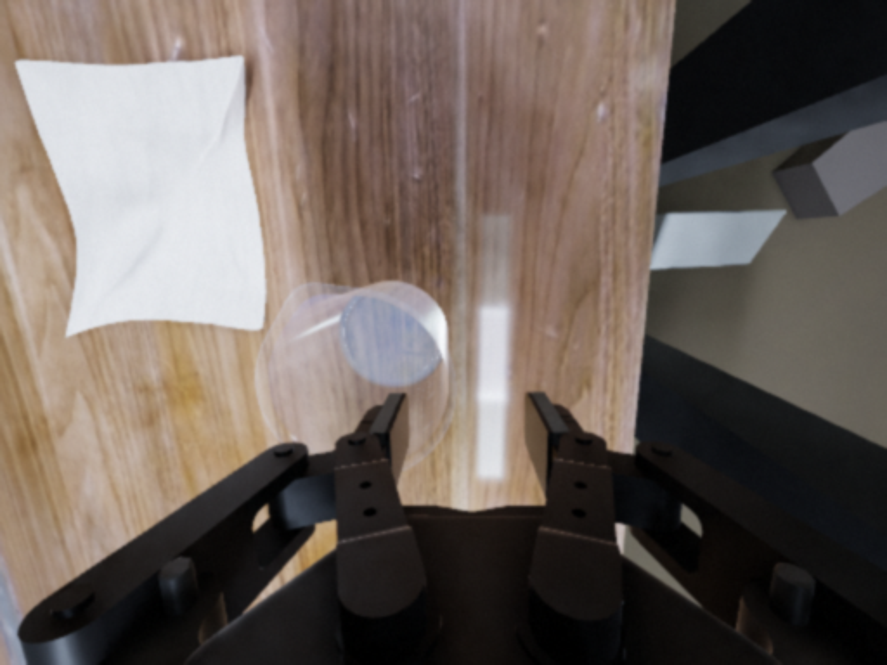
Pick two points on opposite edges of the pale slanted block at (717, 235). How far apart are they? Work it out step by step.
True size ≈ 10.5 cm
Edge pixels: (716, 211), (719, 266)
Size in the image = √((719 - 716)² + (266 - 211)²) = 55 px
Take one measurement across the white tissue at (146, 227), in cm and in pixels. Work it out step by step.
True size ≈ 14.3 cm
Edge pixels: (130, 65), (156, 319)
Size in the image = √((156 - 130)² + (319 - 65)²) = 255 px
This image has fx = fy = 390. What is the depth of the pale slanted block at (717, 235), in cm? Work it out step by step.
Depth = focal length × true size / size in the image = 390 × 10.5 / 55 = 74.5 cm
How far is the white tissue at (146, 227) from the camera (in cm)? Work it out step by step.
Depth = focal length × true size / size in the image = 390 × 14.3 / 255 = 21.9 cm
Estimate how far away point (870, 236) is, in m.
1.035
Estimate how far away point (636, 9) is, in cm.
20.1
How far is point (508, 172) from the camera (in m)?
0.220
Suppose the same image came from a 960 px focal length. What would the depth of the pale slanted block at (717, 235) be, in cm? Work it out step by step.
Depth = focal length × true size / size in the image = 960 × 10.5 / 55 = 183.3 cm
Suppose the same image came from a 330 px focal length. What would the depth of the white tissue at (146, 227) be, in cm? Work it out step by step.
Depth = focal length × true size / size in the image = 330 × 14.3 / 255 = 18.5 cm
